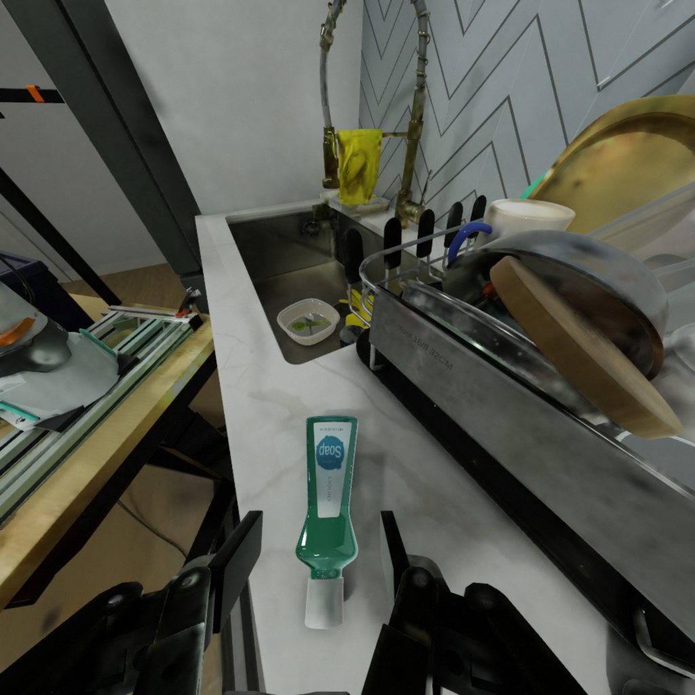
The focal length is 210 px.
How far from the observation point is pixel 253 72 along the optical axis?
582 mm

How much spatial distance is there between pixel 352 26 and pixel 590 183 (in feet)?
2.904

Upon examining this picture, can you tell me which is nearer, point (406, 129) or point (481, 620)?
point (481, 620)

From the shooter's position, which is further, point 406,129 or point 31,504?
point 406,129

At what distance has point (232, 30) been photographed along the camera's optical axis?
20.61 inches

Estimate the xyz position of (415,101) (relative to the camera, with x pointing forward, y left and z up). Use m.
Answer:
(0.459, -0.147, 0.530)

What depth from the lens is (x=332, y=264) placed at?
974 mm

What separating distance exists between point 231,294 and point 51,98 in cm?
85.6

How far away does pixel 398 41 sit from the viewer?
55.4cm

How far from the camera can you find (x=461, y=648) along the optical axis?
0.061m

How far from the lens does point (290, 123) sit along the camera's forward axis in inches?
26.99

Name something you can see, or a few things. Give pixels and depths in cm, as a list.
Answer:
- round wooden coaster (568,349): 7.1 cm
- off-white plastic bowl (318,309): 71.7 cm
- dish rack (538,440): 11.4 cm
- faucet (415,130): 48.6 cm
- dish soap (331,512): 15.6 cm

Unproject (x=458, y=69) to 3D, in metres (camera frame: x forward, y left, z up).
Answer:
(0.462, -0.241, 0.602)

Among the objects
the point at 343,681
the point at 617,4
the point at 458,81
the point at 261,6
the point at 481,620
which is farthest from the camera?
the point at 261,6

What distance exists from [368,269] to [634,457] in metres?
0.782

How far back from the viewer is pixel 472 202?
0.529 m

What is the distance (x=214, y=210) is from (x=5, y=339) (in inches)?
24.48

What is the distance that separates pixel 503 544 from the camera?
6.58 inches
